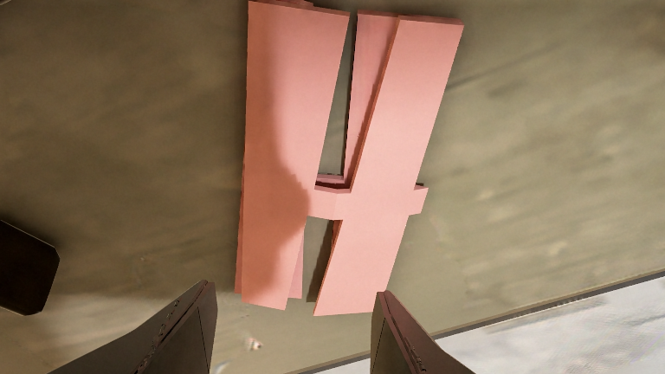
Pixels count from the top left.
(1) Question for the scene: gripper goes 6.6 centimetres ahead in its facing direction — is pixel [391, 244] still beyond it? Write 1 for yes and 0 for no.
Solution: 0
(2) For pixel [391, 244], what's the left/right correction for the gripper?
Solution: 2.3 centimetres right
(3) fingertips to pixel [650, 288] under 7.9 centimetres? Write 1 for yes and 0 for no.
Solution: 0
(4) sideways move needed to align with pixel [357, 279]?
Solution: 1.4 centimetres right
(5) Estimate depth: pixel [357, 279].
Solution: 22.2 centimetres
